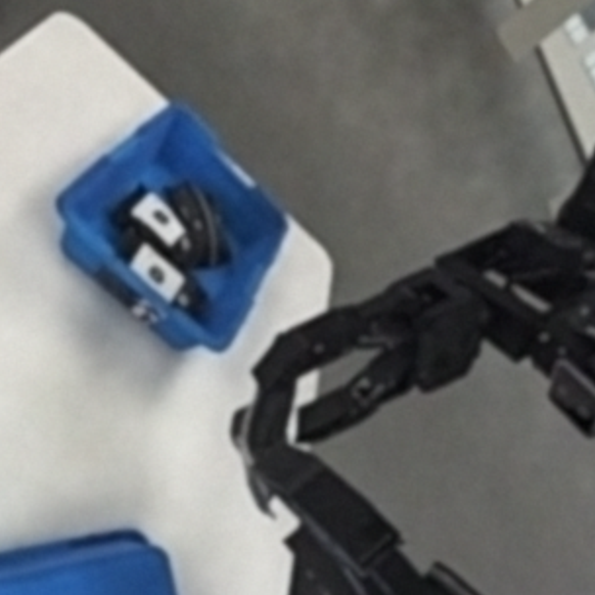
What's the spatial distance between the black packet at [147, 212] and the surface at [20, 75]?
Answer:
24.1 centimeters
I need to know which is nearer the camera, the surface at [20, 75] or the blue bin at [259, 224].
Answer:
the surface at [20, 75]
I want to know how far the black packet at [147, 212] is from the camera.
Answer:
60.5 centimeters
Find the depth of the surface at [417, 578].
Answer:
20.2 centimeters
Between the surface at [36, 437] and the surface at [233, 398], which is at greater depth?
Answer:
the surface at [233, 398]
Estimate the camera's range to the surface at [394, 572].
Answer:
20.1 centimeters
Distance from the blue bin at [259, 224] to the surface at [255, 410]?
Answer:
48.7 centimeters
Depth estimate for the surface at [255, 410], please.
Answer:
32.1 centimeters
